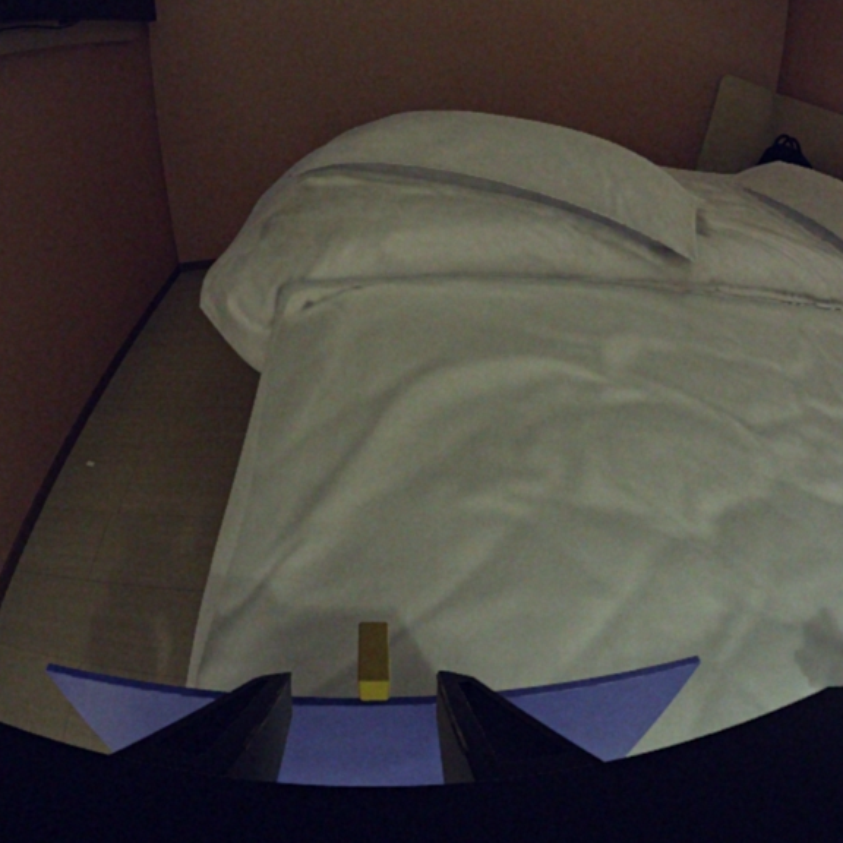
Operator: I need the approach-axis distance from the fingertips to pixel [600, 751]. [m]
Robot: 0.041 m
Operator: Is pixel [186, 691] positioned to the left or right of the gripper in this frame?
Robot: left
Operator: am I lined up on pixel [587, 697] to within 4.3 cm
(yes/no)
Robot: no
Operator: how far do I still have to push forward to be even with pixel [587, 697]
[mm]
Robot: 14 mm
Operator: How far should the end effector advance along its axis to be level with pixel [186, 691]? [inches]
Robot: 0.4 in
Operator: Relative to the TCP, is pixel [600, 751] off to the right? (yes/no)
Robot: yes
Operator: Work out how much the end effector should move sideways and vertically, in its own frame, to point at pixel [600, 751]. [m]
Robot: right: 0.081 m, down: 0.048 m
